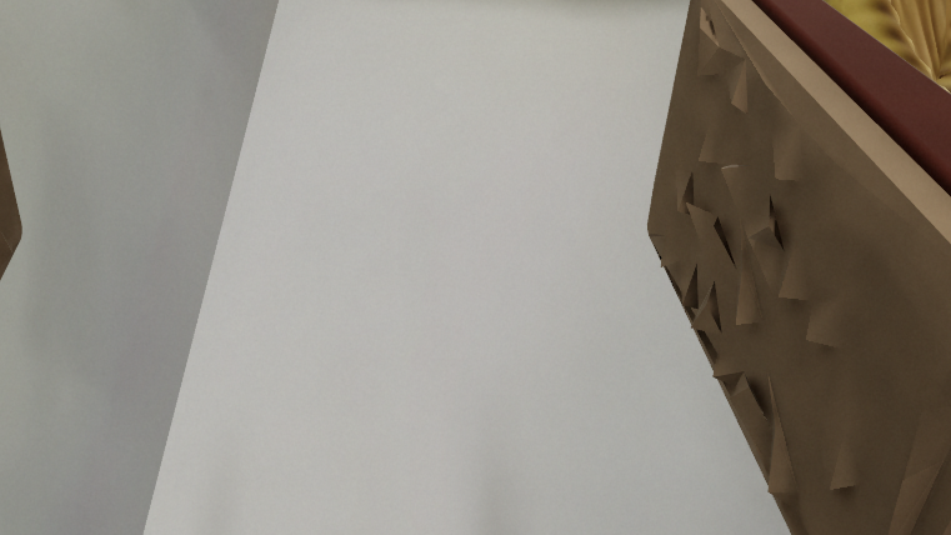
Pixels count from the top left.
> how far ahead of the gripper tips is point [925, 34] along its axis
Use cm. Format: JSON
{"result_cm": 13.2}
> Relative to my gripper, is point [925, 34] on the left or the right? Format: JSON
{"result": "right"}
